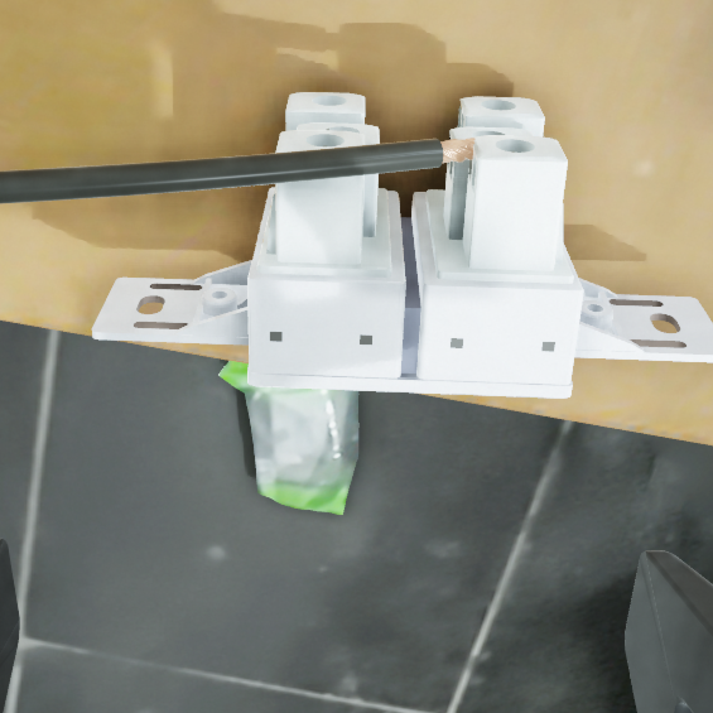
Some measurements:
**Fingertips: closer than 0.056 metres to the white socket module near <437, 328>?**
Yes.

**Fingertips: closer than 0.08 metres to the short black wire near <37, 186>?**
Yes.

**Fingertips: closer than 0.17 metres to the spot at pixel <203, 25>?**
Yes.

